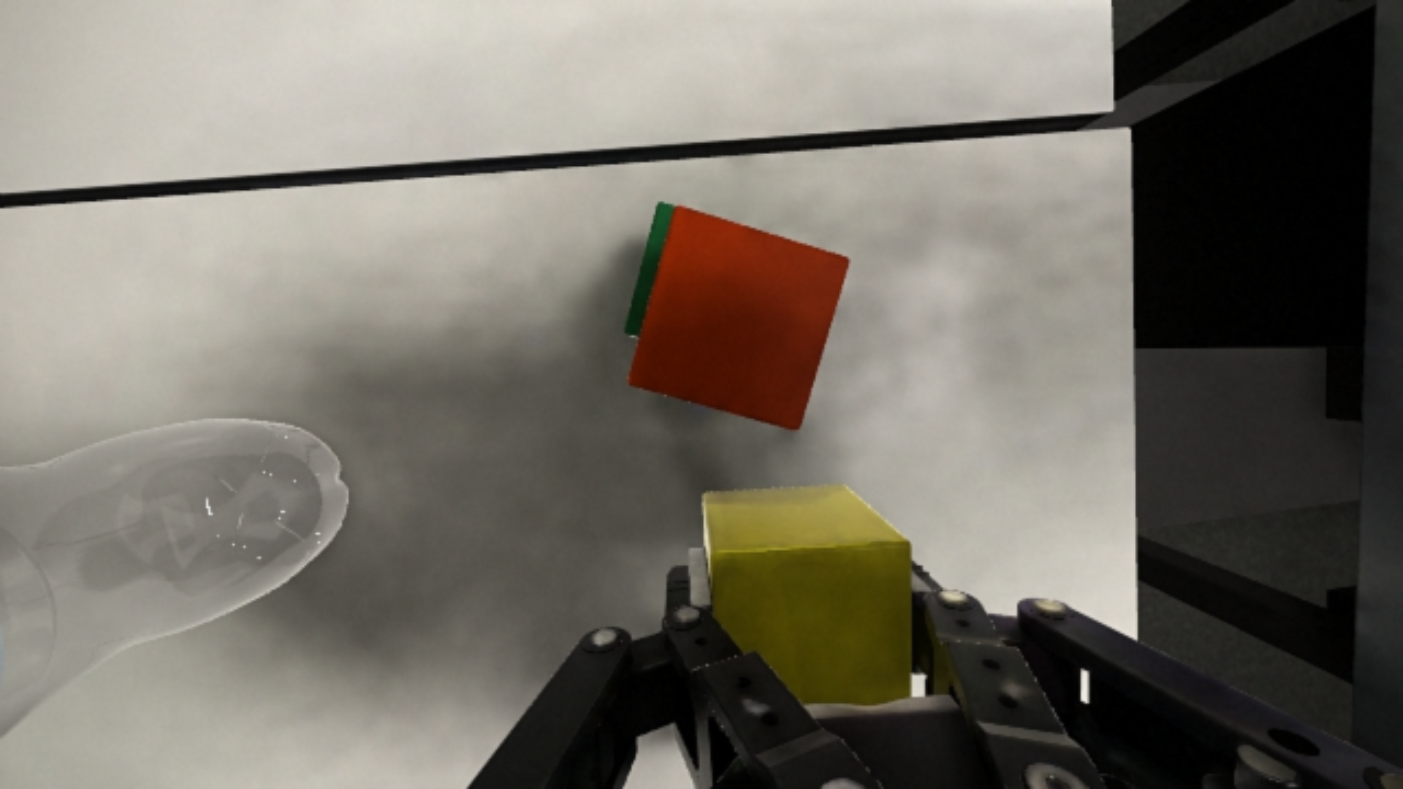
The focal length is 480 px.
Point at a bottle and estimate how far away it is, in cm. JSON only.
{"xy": [71, 557], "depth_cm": 11.9}
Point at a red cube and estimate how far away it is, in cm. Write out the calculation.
Pixel: (763, 323)
Edge pixels: (712, 407), (762, 231)
Size in the image = √((762 - 712)² + (407 - 231)²) = 183 px
True size ≈ 4.9 cm
Distance = focal length · true size / size in the image = 480 · 4.9 / 183 = 12.9 cm
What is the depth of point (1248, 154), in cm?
33.1
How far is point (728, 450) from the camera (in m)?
0.235
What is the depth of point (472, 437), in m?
0.226
